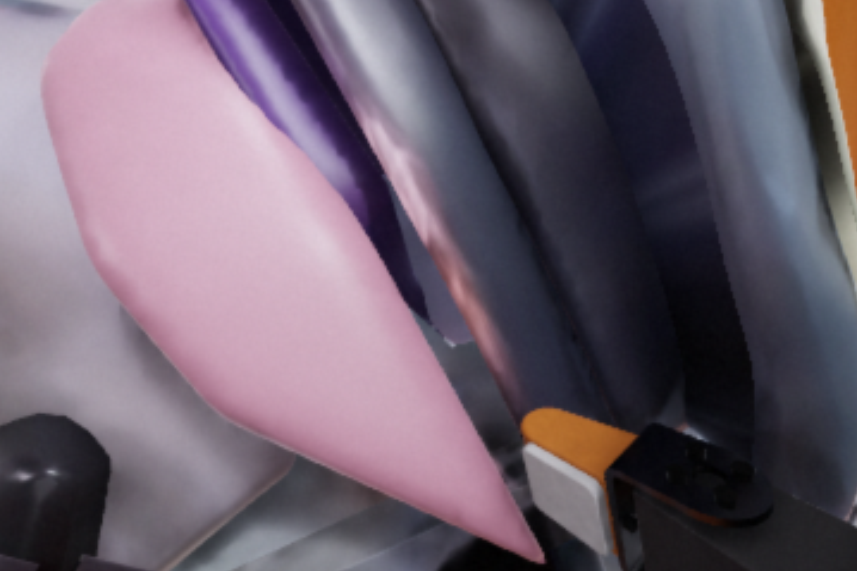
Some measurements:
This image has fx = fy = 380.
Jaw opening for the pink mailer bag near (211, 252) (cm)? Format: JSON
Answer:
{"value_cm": 6.7}
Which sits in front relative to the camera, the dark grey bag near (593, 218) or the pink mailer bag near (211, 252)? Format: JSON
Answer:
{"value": "pink mailer bag"}
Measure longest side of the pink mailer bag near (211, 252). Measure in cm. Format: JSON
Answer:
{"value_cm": 20.0}
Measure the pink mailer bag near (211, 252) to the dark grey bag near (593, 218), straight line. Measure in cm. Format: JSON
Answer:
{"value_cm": 12.7}
